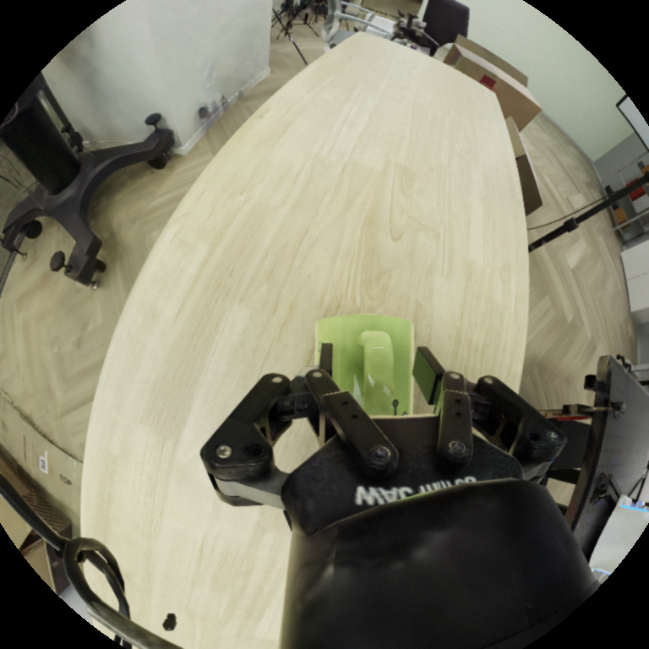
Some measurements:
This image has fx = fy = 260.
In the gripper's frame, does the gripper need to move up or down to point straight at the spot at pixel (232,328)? down
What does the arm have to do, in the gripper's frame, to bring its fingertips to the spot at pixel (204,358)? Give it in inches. 6.1 to the left; 1.4 down; 2.2 forward
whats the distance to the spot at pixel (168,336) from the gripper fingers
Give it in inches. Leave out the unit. 8.0
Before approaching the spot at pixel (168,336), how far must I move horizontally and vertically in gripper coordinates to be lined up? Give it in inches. 7.7 to the left; 0.6 down
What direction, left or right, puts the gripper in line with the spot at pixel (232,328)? left
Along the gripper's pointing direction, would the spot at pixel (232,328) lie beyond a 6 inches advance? no
